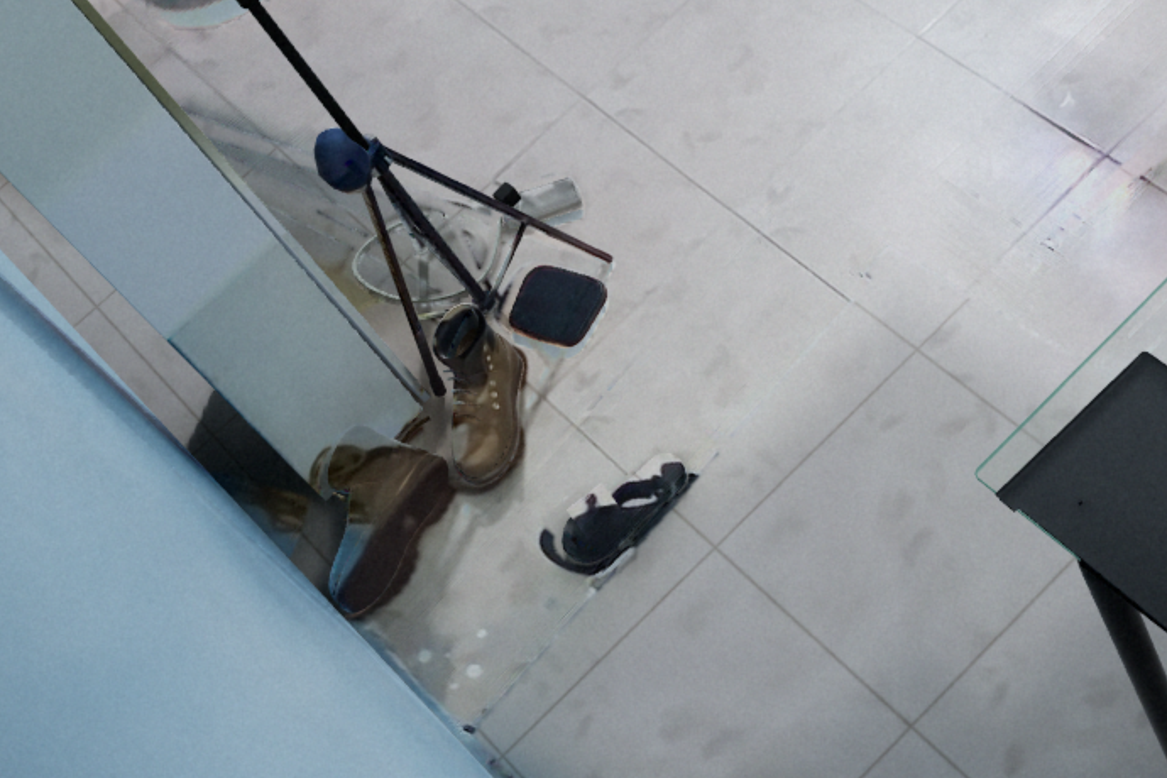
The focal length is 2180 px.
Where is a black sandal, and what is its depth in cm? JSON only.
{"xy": [589, 533], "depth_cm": 339.7}
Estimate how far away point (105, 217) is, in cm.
308.1
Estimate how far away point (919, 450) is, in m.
3.359
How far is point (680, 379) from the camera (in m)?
3.575
